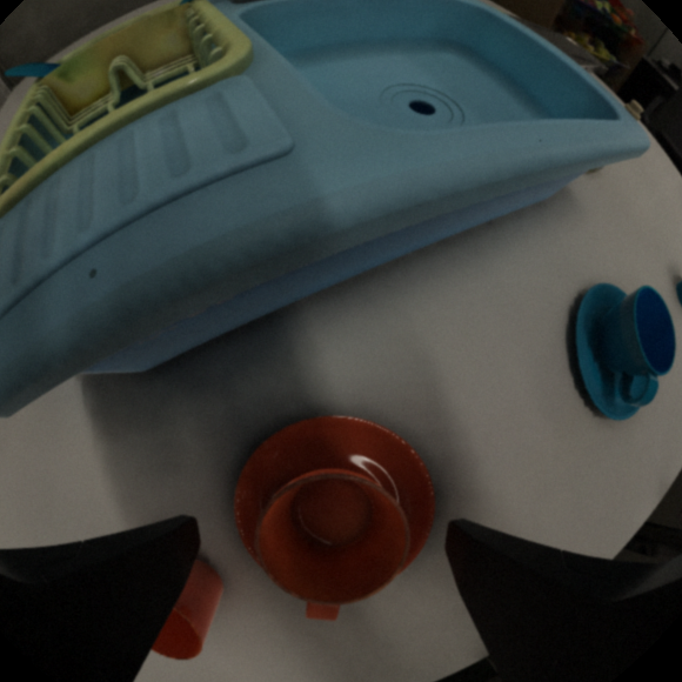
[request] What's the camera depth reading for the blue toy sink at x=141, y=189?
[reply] 2.5 inches
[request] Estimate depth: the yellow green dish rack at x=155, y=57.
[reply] 5.0 inches
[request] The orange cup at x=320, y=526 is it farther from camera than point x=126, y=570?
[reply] yes
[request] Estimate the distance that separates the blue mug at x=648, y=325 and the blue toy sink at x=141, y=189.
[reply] 11.4 inches
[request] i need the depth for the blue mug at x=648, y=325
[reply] 5.7 inches
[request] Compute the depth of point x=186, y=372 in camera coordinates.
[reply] 6.1 inches
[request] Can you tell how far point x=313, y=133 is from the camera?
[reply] 2.8 inches
